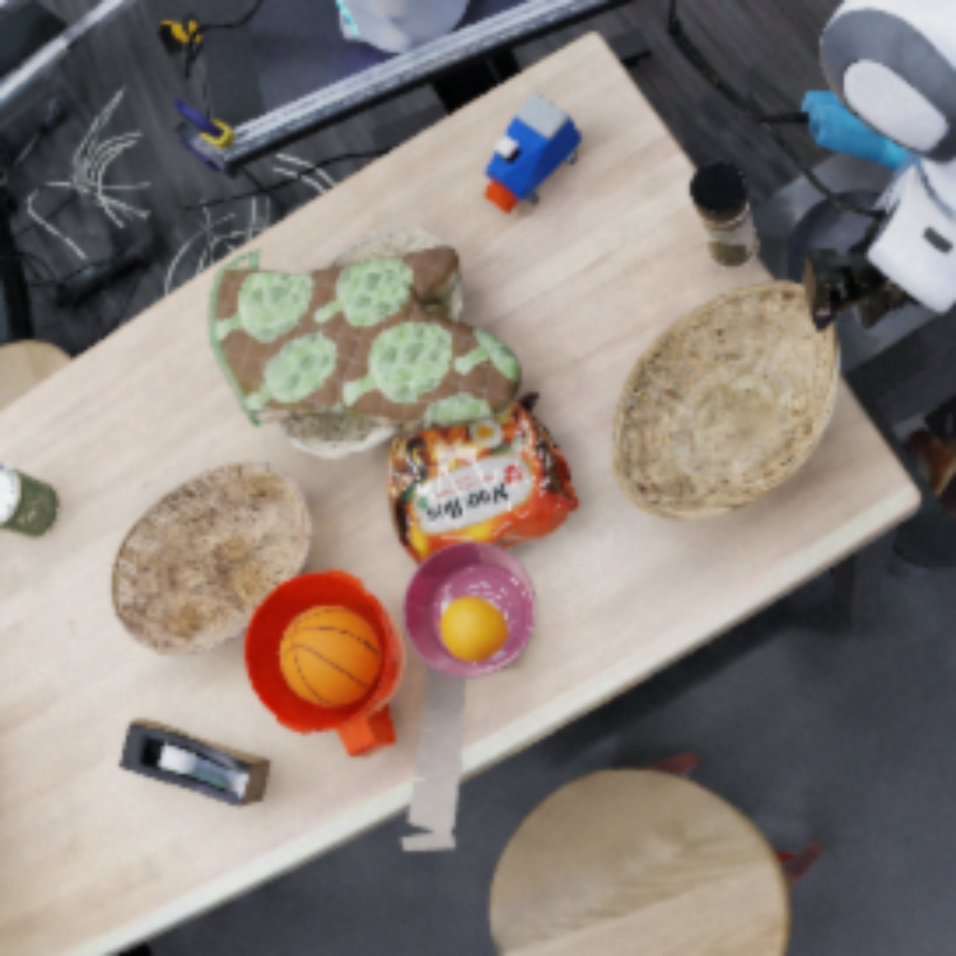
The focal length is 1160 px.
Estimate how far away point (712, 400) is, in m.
1.03
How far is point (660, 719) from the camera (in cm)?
191.0
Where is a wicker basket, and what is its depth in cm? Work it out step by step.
Position in the image: (737, 411)
Endpoints: (663, 329), (786, 479)
Apparent span = sqrt((786 - 663)**2 + (479 - 329)**2) = 194 px
Actual span ~ 17.1 cm
Distance from the camera = focal length * actual span / apparent span = 1160 * 17.1 / 194 = 102.2 cm
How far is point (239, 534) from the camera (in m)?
1.08
